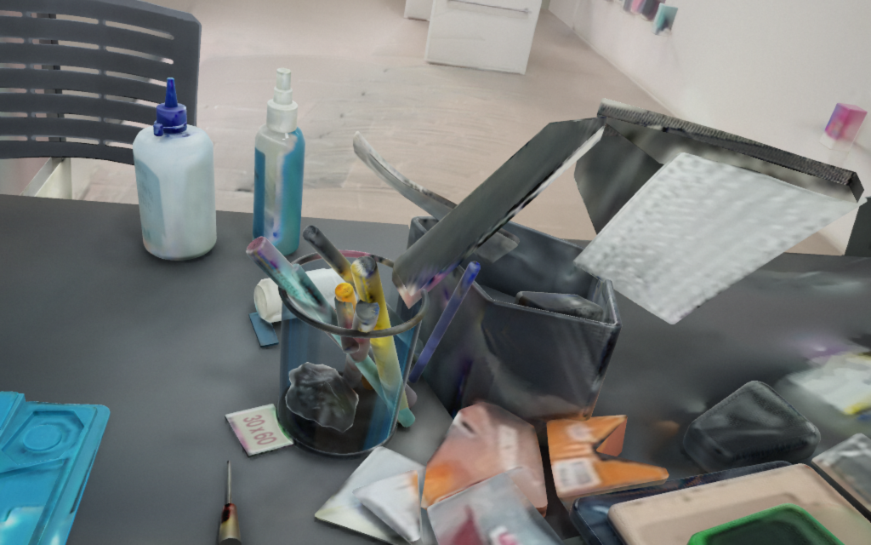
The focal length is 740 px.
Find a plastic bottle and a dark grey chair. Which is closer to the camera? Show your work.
Plastic bottle: at (281, 222), depth: about 61.6 cm
Dark grey chair: at (151, 44), depth: about 113.7 cm
Comparison: 61.6 < 113.7
Closer to the camera: plastic bottle
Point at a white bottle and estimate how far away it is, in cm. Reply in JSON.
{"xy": [171, 206], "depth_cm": 57.2}
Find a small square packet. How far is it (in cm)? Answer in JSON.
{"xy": [252, 427], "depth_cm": 45.6}
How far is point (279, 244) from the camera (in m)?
0.627
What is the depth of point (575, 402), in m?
0.470
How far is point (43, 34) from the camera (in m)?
1.122
